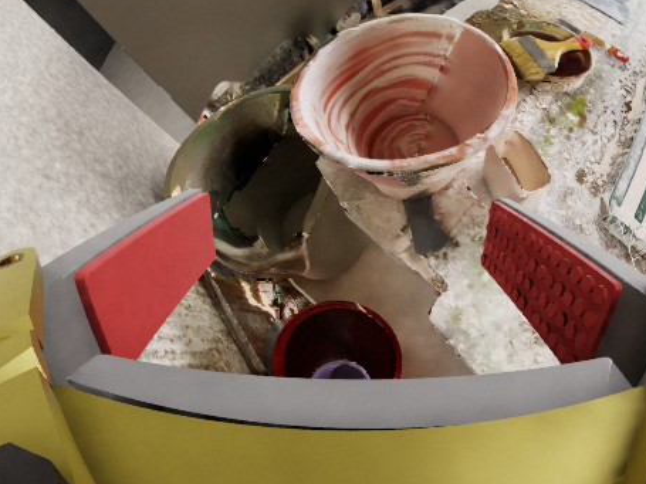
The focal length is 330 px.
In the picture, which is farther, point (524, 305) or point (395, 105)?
point (395, 105)

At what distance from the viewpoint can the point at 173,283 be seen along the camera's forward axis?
7.3cm

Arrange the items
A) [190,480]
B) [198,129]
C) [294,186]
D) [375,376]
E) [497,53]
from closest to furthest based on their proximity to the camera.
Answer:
[190,480] < [497,53] < [375,376] < [198,129] < [294,186]

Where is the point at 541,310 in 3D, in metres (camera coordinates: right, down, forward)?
(0.049, 0.015, 0.060)

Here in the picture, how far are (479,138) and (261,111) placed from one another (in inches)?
33.43

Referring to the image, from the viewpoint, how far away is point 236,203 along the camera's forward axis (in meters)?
1.05

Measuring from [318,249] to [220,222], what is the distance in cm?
31.1

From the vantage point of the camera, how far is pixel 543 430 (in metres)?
0.02

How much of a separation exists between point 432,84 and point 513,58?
0.597 feet

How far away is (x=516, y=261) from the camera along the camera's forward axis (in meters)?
0.07

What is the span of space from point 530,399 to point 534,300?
0.176ft

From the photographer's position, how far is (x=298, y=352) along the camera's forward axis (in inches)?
32.23

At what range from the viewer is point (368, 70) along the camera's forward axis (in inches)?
17.15

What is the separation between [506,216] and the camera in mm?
80

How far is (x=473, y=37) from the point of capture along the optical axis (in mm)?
329

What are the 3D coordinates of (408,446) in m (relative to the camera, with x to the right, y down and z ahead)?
(0.005, 0.013, 0.017)

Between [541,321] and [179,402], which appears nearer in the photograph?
[179,402]

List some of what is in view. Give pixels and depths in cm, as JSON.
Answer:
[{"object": "narrow molding strip", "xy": [643, 198], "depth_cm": 33.5}, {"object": "plaster-smeared bucket", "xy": [418, 97], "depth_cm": 47.6}, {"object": "flat blue-grey sheet", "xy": [609, 3], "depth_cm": 46.9}, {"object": "yellow paint brush", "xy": [528, 64], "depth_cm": 42.9}]
